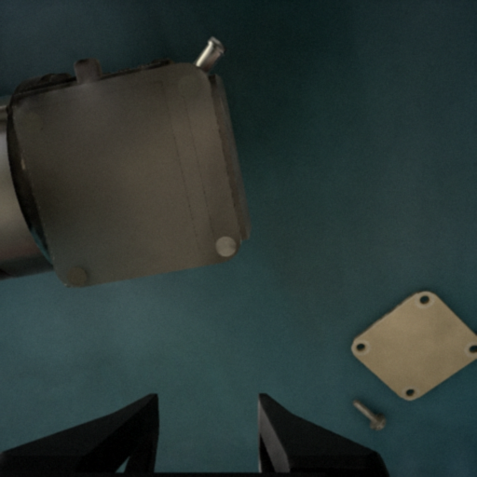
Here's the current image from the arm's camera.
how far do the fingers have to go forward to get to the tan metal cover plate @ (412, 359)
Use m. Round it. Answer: about 0.19 metres
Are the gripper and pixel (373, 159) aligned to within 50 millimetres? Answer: nope
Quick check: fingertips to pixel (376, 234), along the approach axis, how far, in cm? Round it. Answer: about 17 centimetres
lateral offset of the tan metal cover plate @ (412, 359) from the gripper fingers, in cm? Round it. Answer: right 13 centimetres
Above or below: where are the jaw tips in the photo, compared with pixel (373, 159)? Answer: below
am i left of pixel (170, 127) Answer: nope
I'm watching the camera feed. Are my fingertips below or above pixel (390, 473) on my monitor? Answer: above
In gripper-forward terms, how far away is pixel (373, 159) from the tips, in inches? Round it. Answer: about 7 inches
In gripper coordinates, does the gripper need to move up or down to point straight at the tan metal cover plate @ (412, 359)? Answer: down
